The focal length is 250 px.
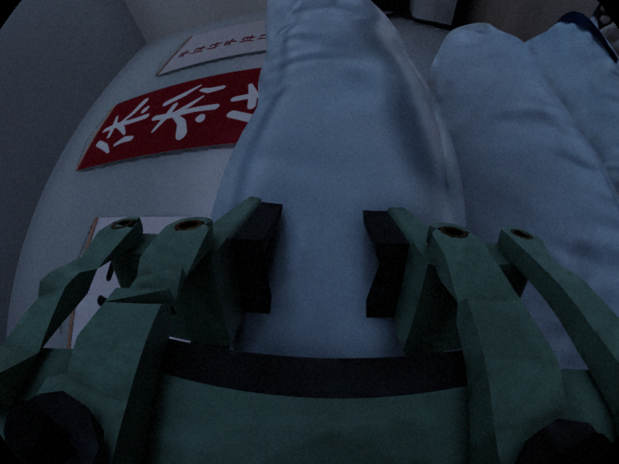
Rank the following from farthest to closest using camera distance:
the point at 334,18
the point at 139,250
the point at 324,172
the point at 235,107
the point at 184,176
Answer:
the point at 235,107
the point at 184,176
the point at 334,18
the point at 324,172
the point at 139,250

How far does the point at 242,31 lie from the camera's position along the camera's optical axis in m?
1.286

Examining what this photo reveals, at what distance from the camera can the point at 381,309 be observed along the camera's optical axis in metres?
0.061

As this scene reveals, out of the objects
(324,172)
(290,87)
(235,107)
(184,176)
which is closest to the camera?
(324,172)

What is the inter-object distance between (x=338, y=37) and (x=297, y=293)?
177 mm

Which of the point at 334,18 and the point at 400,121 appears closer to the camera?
the point at 400,121

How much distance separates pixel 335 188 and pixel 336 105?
4.7 centimetres

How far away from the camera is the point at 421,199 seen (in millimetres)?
78

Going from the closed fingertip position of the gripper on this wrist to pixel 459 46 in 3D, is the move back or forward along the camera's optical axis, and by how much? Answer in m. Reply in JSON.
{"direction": "forward", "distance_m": 0.150}

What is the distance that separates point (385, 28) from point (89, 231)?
1188 millimetres

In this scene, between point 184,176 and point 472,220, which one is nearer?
point 472,220

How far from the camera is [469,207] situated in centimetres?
19.3

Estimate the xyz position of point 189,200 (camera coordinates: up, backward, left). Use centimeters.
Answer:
(10.9, -80.0, 41.1)

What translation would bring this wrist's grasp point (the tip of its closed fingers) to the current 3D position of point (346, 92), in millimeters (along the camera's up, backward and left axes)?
(59, -4, -12)

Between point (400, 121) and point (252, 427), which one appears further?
point (400, 121)

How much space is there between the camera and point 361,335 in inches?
2.37

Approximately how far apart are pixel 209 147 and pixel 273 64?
822 mm

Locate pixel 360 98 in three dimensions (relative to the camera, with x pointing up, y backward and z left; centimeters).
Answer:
(6.0, -10.2, -2.3)

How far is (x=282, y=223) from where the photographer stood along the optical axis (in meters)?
0.077

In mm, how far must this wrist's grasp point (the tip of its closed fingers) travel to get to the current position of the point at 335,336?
54

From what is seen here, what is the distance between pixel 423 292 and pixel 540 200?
185 mm

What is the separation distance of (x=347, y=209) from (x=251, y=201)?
31 millimetres

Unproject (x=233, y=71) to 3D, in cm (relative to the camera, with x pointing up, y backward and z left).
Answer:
(83.0, -109.5, 39.3)

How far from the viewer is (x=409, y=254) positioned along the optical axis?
0.174 feet

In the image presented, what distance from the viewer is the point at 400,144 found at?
87 mm

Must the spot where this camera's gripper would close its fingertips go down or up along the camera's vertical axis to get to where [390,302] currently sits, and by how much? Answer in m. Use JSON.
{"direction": "down", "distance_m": 0.024}

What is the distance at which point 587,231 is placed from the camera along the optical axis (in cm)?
10.2
